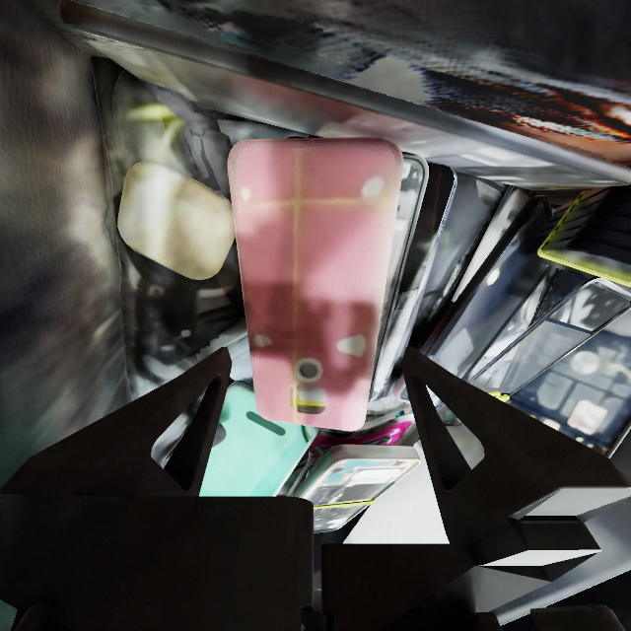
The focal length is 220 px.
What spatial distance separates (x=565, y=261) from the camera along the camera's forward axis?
0.125m

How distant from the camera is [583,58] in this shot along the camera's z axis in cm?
5.3

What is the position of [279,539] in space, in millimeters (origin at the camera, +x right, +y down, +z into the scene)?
(-7, 42, 42)

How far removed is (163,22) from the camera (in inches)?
2.37

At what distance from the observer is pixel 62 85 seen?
70 mm

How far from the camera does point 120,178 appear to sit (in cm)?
10.2

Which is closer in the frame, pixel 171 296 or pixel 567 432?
pixel 171 296

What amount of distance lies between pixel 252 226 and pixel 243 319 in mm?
72

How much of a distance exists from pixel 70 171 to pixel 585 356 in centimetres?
33.8

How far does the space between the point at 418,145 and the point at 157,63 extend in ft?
0.309

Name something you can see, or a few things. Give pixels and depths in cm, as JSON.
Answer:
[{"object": "pink phone back cover", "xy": [312, 231], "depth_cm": 10.7}, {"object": "cream rounded case", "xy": [197, 250], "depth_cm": 11.9}]

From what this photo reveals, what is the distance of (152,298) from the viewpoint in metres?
0.128

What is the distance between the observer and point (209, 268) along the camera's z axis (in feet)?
0.412

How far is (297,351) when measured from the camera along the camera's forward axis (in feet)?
0.446

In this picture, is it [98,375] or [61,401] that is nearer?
[61,401]

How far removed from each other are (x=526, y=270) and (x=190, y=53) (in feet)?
0.758

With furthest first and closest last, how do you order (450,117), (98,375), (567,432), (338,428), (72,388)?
(567,432)
(338,428)
(98,375)
(72,388)
(450,117)

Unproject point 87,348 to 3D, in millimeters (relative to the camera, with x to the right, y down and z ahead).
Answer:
(-104, 15, 102)
